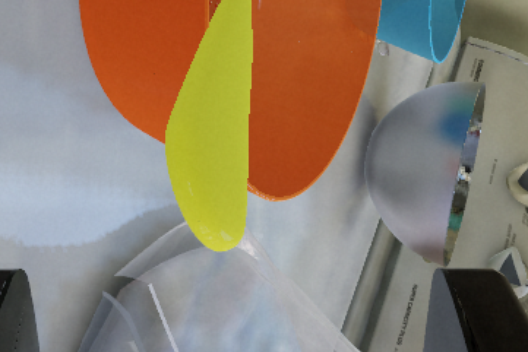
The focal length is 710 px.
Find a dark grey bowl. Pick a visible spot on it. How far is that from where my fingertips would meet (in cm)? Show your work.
Where the fingertips would meet: pixel (227, 327), depth ≈ 7.9 cm
Dark grey bowl: pixel (433, 142), depth ≈ 41.2 cm
Ahead = object depth - fingertip depth = 41.2 - 7.9 = 33.3 cm
Right of the fingertips ≈ 11.0 cm
Down from the fingertips ≈ 1.0 cm
Distance = √(ahead² + right² + down²) = √(33.3² + 11.0² + 1.0²) = 35.1 cm
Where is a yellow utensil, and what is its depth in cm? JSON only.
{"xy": [209, 173], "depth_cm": 9.9}
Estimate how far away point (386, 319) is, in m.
0.557
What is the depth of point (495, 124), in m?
0.690
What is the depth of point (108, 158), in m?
0.205
